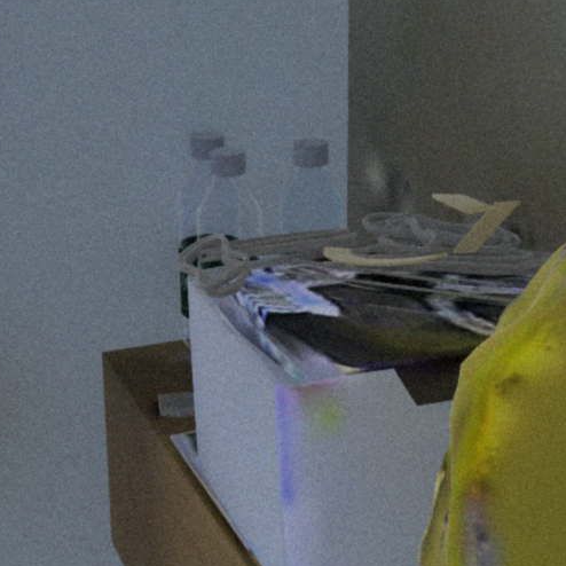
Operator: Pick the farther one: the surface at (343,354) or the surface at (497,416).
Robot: surface at (343,354)
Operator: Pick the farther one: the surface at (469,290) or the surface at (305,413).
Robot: surface at (469,290)
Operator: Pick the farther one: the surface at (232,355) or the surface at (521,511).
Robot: surface at (232,355)
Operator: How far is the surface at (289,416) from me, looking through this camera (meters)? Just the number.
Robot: 0.761
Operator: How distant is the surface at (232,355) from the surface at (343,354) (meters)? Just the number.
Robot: 0.083
